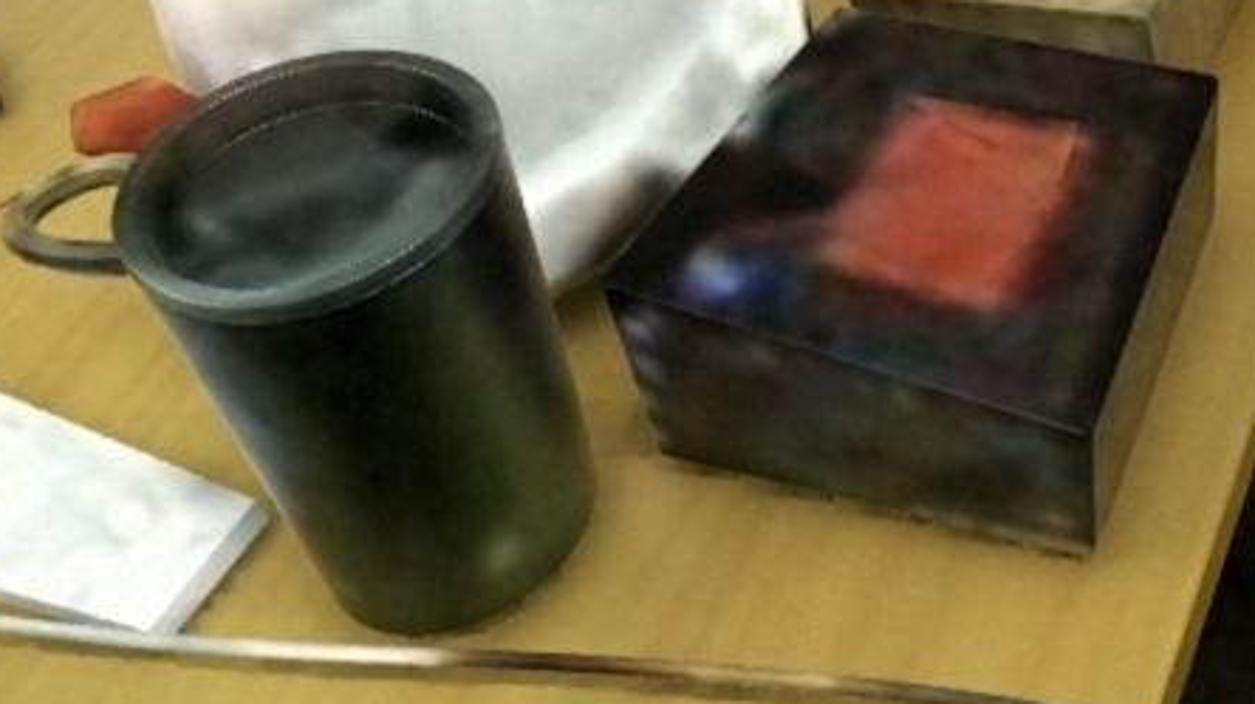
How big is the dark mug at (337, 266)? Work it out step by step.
True size ≈ 13.6 cm
Edge pixels: (189, 107), (585, 533)
Size in the image = √((585 - 189)² + (533 - 107)²) = 582 px
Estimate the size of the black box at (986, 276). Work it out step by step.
True size ≈ 12.4 cm
Edge pixels: (667, 200), (1177, 322)
Size in the image = √((1177 - 667)² + (322 - 200)²) = 524 px
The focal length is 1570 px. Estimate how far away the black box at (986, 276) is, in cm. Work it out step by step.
Distance = focal length · true size / size in the image = 1570 · 12.4 / 524 = 37.2 cm
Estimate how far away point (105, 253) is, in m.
0.320
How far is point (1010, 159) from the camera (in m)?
0.371
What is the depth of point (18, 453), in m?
0.470
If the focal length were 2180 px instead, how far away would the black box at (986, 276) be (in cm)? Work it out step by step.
Distance = focal length · true size / size in the image = 2180 · 12.4 / 524 = 51.6 cm
